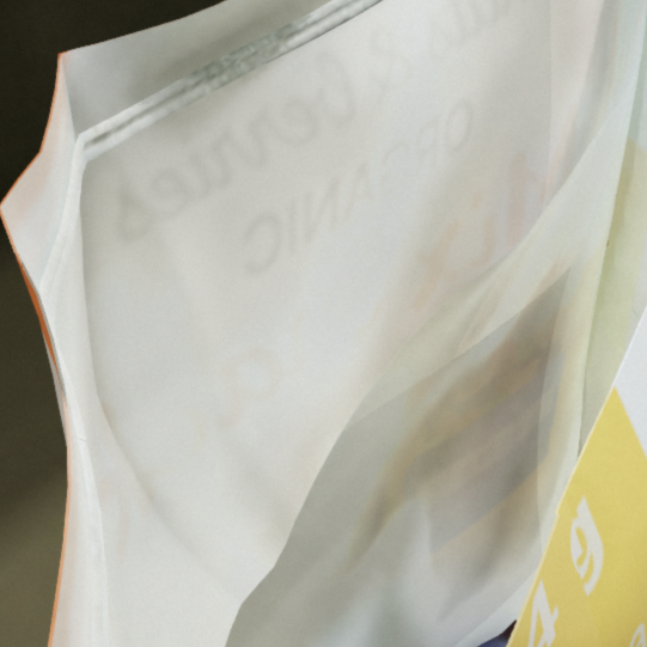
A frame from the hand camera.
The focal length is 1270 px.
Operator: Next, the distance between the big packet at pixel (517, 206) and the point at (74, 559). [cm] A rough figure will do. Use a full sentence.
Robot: The segment joining the big packet at pixel (517, 206) and the point at (74, 559) has a length of 15 centimetres.
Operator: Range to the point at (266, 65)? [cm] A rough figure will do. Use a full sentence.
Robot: The distance from the camera to the point at (266, 65) is 16 centimetres.
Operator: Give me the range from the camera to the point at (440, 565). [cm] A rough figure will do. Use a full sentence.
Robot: Looking through the camera, the point at (440, 565) is about 33 centimetres away.
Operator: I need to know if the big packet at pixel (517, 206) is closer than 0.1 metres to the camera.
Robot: no
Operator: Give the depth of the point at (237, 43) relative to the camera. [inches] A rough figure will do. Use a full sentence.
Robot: Relative to the camera, the point at (237, 43) sits at a depth of 6 inches.
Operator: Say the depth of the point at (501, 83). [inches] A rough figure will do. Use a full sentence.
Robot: From the lens, the point at (501, 83) is about 8 inches away.
